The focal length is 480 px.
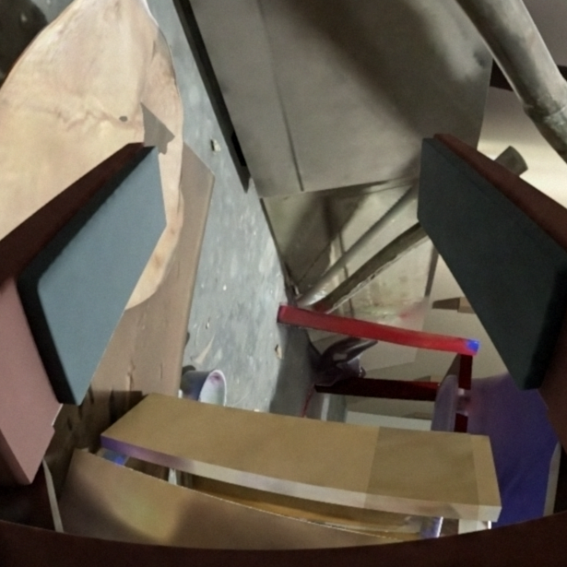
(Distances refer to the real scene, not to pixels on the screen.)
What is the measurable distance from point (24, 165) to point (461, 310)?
52.32 inches

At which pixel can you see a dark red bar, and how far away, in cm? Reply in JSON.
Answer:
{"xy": [413, 388], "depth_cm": 144.7}

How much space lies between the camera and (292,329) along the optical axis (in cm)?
115.1

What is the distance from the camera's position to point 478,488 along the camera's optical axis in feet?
0.64

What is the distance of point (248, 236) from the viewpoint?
29.89 inches

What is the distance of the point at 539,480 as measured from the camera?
2.470 ft

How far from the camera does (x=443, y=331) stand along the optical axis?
5.190ft

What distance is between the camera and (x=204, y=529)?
202 millimetres

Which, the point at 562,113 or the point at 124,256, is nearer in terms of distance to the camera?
the point at 124,256

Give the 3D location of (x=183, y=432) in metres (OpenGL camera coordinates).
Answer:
(-0.055, -0.084, -0.257)

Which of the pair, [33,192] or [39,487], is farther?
[33,192]

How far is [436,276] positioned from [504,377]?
1.273 ft

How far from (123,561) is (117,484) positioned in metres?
0.23

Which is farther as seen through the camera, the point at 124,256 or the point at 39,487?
the point at 124,256

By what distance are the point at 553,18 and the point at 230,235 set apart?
56.9 centimetres

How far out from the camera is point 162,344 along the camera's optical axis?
33.1 cm

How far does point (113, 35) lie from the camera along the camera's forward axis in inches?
8.40

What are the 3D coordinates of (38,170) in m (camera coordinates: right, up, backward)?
(-0.109, 0.049, -0.191)
